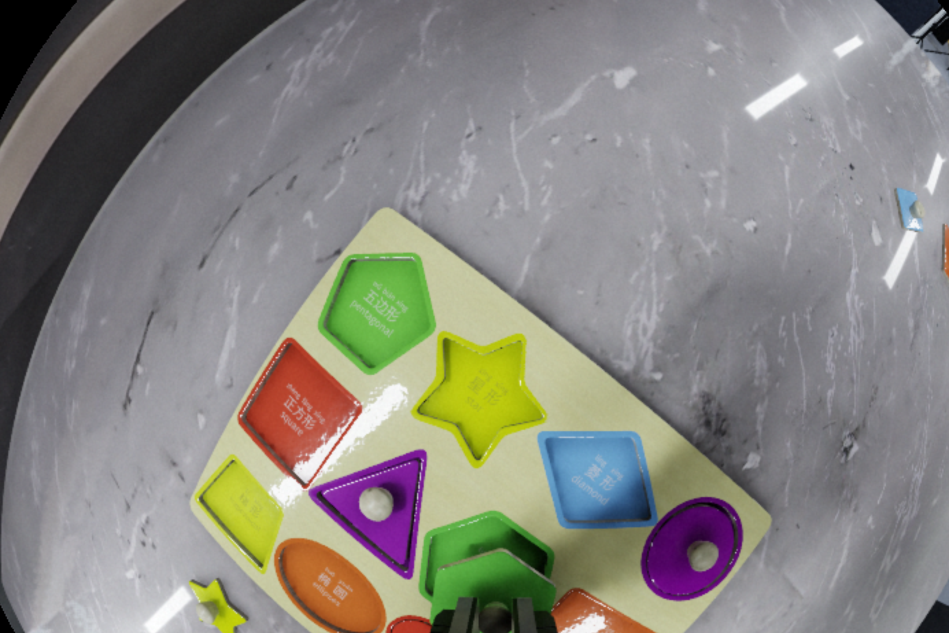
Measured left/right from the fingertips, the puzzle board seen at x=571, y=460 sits 29 mm right.
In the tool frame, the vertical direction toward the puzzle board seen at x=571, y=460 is up.
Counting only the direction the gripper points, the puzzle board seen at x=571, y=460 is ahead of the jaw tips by 30 mm.
